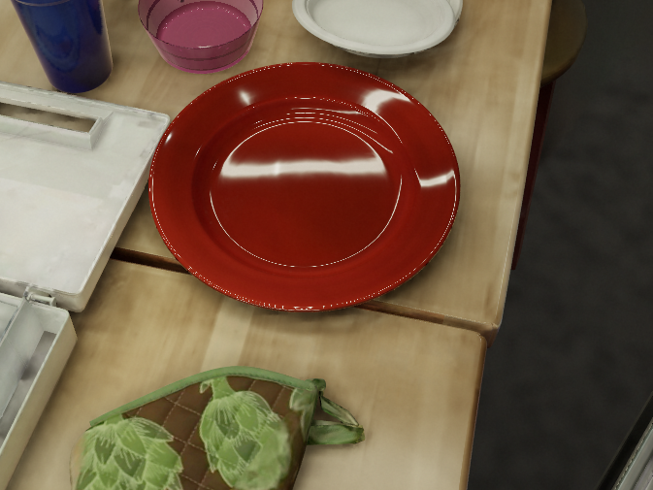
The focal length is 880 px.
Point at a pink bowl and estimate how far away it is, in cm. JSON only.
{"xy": [233, 21], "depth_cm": 88.0}
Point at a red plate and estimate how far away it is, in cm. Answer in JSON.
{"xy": [328, 222], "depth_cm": 73.3}
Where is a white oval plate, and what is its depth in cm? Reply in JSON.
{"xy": [356, 26], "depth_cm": 83.4}
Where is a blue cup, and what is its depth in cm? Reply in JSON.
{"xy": [60, 48], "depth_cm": 77.7}
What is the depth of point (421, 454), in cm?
62.2
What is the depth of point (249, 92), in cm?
80.1
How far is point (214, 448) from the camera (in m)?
0.60
